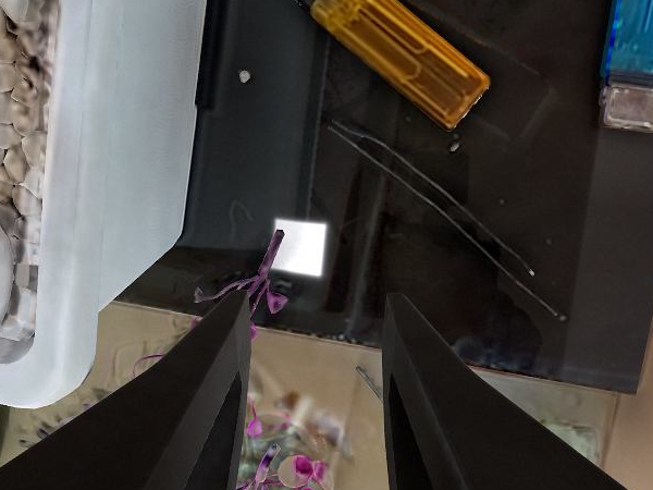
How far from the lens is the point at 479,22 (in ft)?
0.778

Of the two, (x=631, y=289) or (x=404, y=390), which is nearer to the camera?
(x=404, y=390)

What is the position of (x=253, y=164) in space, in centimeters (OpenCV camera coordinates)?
(-3.0, -3.2, 25.8)

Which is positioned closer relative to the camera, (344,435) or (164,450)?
(164,450)

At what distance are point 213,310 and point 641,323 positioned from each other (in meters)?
0.193

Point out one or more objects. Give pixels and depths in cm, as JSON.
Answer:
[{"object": "orange lighter", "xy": [368, 20], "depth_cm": 23.2}, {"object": "flower sprig", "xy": [291, 477], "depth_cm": 23.4}]

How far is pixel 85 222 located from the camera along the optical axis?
138 mm

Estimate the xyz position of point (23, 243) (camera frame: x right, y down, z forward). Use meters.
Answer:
(-0.071, 0.000, 0.149)

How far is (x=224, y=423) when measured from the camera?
0.342 ft

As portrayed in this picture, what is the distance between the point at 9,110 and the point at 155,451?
113mm

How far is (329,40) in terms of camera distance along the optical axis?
0.812 feet

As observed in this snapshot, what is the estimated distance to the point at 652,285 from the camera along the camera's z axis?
0.236 m

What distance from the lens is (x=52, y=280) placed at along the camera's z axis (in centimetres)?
13.8

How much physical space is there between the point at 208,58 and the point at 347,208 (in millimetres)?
83

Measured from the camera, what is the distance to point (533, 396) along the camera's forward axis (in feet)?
0.819

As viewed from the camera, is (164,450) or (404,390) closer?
(164,450)

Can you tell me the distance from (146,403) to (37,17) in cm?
10.9

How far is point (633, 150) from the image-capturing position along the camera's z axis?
232mm
